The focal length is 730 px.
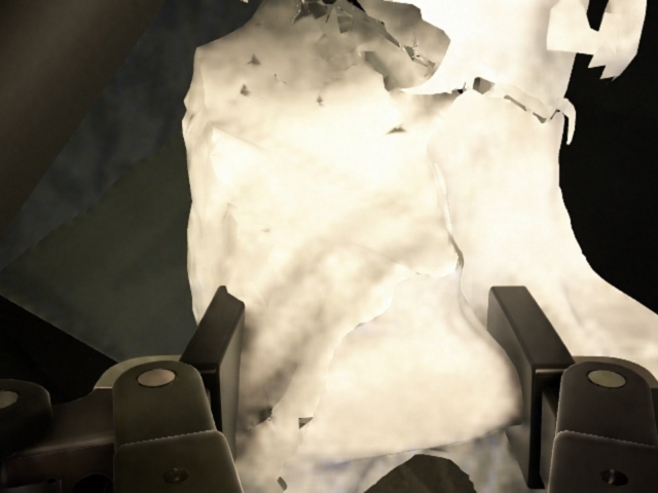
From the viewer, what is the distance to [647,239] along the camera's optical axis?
16.24 inches

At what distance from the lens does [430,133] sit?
0.148m

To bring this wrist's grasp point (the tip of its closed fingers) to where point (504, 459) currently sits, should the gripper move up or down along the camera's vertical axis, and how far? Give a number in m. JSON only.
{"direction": "down", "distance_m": 0.022}

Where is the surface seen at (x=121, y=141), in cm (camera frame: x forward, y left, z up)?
(39.8, 11.1, 5.7)

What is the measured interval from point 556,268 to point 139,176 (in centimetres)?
36.3

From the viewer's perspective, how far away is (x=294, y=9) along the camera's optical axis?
0.183 m

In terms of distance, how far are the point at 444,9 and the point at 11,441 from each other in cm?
10.1

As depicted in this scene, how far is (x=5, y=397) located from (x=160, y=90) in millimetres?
314

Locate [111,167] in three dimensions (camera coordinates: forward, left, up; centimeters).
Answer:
(41.5, 12.2, 4.4)

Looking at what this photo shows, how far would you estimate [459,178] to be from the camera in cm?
15.1

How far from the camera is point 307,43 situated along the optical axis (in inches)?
6.94

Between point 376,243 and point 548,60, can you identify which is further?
point 548,60

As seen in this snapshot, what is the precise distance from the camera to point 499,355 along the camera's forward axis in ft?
0.392

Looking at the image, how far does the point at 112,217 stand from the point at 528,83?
1.296 feet

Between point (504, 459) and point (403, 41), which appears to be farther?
point (403, 41)

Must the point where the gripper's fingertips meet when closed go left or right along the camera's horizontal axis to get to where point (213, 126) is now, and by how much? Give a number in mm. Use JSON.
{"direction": "left", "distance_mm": 34}

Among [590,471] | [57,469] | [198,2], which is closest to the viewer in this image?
[590,471]

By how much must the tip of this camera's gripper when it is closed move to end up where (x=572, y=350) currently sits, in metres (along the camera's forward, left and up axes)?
(0.009, -0.044, -0.006)

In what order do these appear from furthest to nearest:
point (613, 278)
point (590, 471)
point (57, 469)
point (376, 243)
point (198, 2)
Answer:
point (613, 278)
point (198, 2)
point (376, 243)
point (57, 469)
point (590, 471)

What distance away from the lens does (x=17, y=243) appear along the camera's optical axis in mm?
399

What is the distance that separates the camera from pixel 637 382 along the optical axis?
0.096m

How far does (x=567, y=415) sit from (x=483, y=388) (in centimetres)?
2.6

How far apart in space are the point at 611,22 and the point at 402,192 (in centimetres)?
4.8

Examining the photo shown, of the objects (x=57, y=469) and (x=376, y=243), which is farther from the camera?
(x=376, y=243)

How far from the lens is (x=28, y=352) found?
3.001 feet

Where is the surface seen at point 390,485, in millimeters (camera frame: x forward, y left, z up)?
(865, -72, -283)

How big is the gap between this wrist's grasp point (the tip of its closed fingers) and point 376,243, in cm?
2.7
